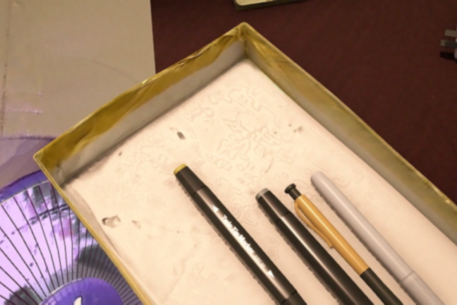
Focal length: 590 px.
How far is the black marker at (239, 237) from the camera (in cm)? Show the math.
Physical span ≈ 1.6 cm
Opposite edges: (230, 246), (247, 231)
Span in the image = √((247 - 230)² + (246 - 231)²) = 23 px
Depth = focal length · physical span / span in the image = 590 · 1.6 / 23 = 41.0 cm
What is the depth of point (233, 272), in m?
0.41
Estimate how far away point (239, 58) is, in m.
0.49
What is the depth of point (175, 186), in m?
0.45
